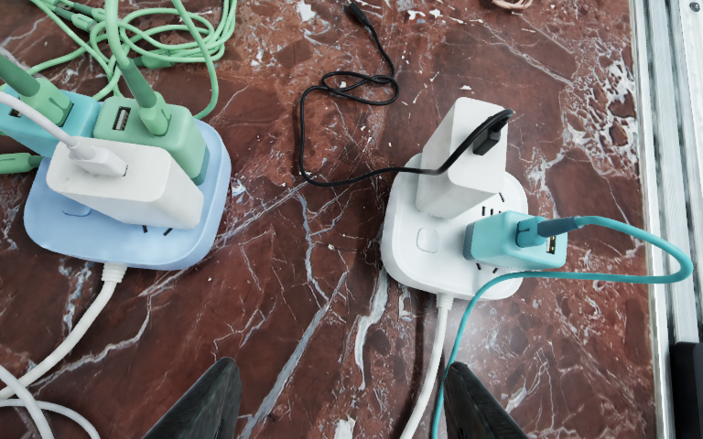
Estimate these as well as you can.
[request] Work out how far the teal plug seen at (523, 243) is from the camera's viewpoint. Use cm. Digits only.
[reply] 17.2
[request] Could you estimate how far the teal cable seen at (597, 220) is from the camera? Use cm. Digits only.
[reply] 13.3
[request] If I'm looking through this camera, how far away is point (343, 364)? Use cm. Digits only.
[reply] 22.0
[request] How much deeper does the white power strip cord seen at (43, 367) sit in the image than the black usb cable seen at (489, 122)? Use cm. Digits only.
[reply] 4.9
